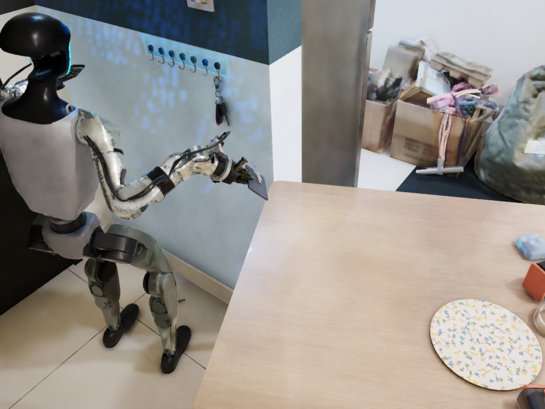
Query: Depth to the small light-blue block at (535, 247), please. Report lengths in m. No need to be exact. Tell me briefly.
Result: I'd estimate 1.0 m.
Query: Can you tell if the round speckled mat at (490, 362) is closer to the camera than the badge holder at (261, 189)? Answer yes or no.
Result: yes
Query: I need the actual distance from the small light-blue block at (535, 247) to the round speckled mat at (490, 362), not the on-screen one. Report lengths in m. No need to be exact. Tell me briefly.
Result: I'd say 0.3 m.
